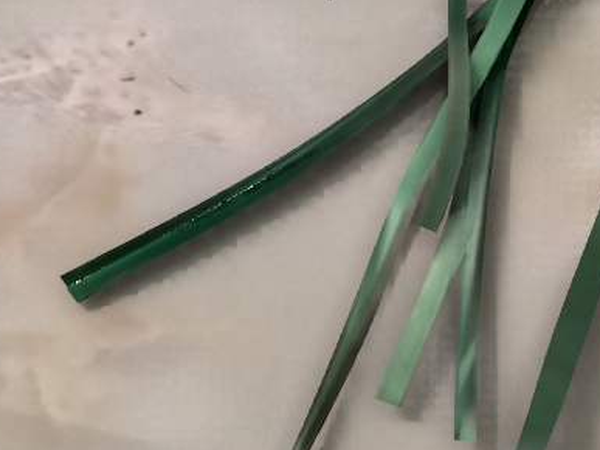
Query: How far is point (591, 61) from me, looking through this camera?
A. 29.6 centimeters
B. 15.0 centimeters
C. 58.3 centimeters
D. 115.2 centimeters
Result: C
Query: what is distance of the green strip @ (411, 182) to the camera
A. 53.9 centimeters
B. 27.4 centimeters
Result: A
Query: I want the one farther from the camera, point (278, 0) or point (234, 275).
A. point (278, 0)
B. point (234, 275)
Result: A
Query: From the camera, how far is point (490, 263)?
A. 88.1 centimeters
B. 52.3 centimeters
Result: B
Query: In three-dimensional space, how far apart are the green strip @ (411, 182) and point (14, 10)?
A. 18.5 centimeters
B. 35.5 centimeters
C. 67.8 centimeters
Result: A
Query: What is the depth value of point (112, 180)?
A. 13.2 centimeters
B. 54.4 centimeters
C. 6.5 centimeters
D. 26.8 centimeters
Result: B
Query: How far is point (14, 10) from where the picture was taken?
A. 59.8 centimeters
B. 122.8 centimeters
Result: A
